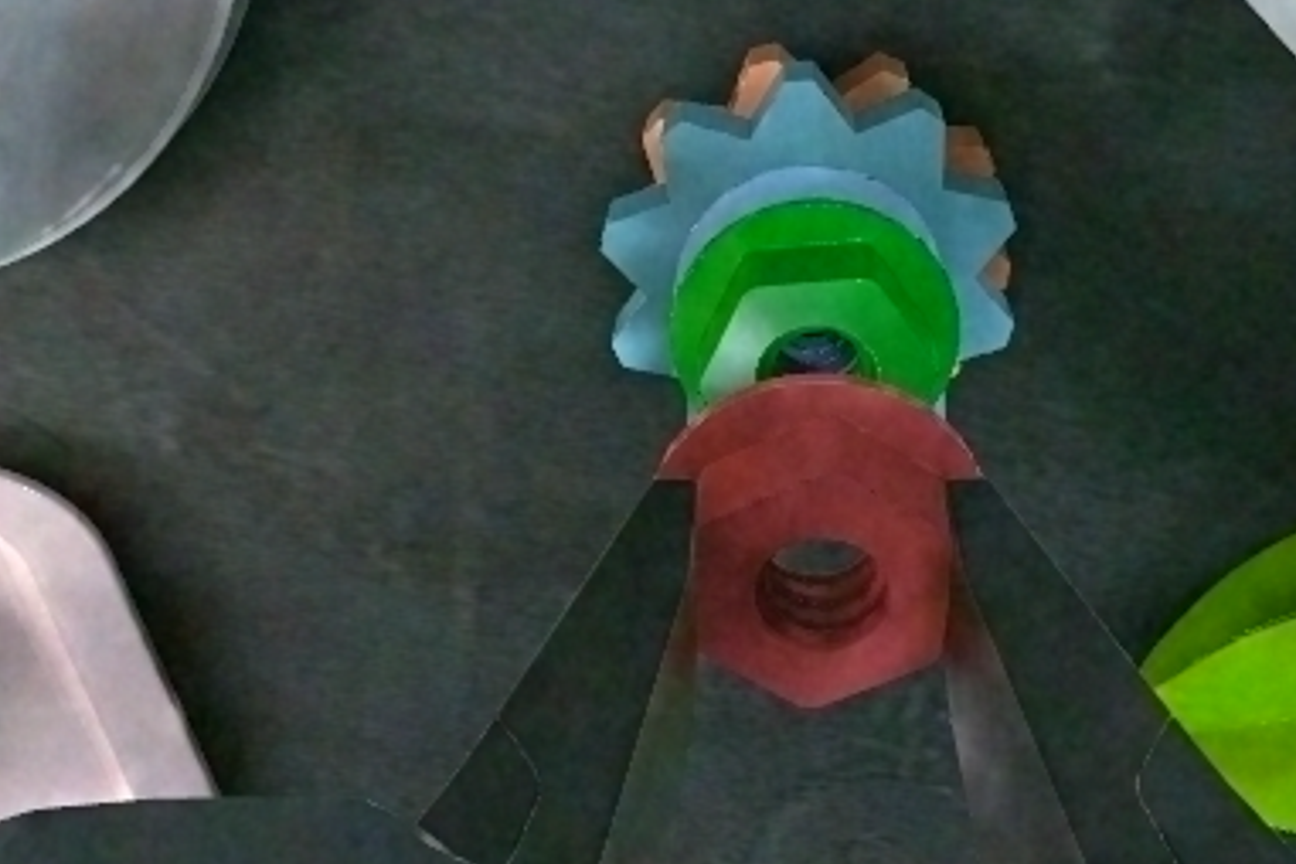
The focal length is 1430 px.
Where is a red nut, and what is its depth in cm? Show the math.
Pixel: (773, 447)
Opposite edges: (791, 374), (870, 687)
Apparent size = √((870 - 791)² + (687 - 374)²) = 323 px
Real size ≈ 3.1 cm
Depth = focal length · real size / apparent size = 1430 · 3.1 / 323 = 13.7 cm
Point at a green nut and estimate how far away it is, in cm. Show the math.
Pixel: (835, 253)
Opposite edges: (673, 305), (955, 301)
Apparent size = √((955 - 673)² + (305 - 301)²) = 282 px
Real size ≈ 3.2 cm
Depth = focal length · real size / apparent size = 1430 · 3.2 / 282 = 16.2 cm
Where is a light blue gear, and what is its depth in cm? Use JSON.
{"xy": [903, 120], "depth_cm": 17.1}
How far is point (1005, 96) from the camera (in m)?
0.188
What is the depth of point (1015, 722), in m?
0.108
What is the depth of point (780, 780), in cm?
24.3
